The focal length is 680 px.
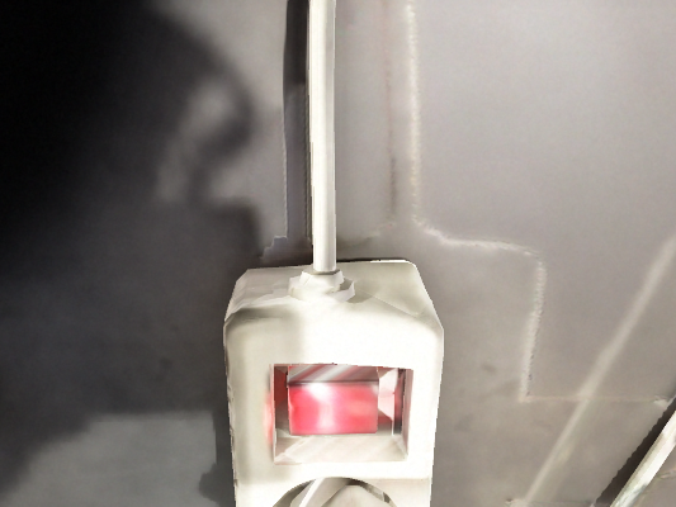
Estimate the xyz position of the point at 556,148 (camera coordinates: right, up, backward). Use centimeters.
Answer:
(6.1, 2.9, -19.1)

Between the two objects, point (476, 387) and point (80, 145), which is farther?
point (476, 387)

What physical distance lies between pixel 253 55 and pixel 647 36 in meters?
0.10

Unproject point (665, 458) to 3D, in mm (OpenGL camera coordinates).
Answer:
(109, -68, -228)

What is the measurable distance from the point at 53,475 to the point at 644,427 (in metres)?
0.20

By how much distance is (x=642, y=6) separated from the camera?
17.7cm

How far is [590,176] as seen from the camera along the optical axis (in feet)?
0.64

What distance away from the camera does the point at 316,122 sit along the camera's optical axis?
0.518 ft

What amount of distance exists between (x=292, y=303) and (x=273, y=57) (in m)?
0.06

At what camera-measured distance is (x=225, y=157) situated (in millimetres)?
186

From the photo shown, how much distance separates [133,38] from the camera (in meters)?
0.17

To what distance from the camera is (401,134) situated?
0.19 metres

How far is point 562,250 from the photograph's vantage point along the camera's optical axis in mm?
203

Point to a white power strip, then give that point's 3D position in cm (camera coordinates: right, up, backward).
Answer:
[310,394], at (-0.7, -3.7, -17.8)

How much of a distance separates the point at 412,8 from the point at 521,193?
0.06m

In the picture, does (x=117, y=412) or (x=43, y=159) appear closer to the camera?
(x=43, y=159)

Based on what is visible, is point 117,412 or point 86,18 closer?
point 86,18

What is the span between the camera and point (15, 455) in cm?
22.3
